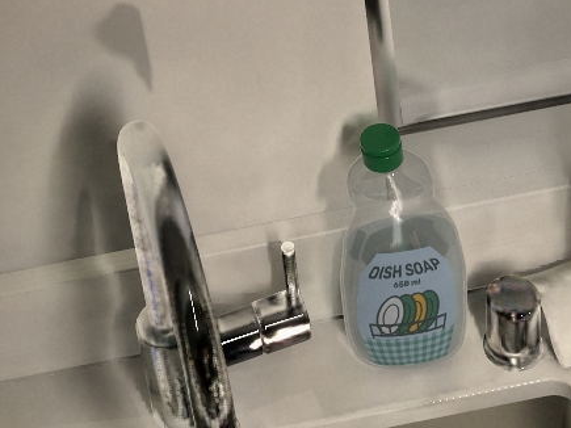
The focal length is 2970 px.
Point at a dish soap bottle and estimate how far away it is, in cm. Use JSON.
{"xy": [402, 247], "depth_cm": 215.6}
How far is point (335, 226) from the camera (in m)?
2.213
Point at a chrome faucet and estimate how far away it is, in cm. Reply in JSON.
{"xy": [288, 328], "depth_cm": 219.1}
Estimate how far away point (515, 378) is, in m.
2.240
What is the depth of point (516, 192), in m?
2.222
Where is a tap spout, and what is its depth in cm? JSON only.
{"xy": [160, 246], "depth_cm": 186.5}
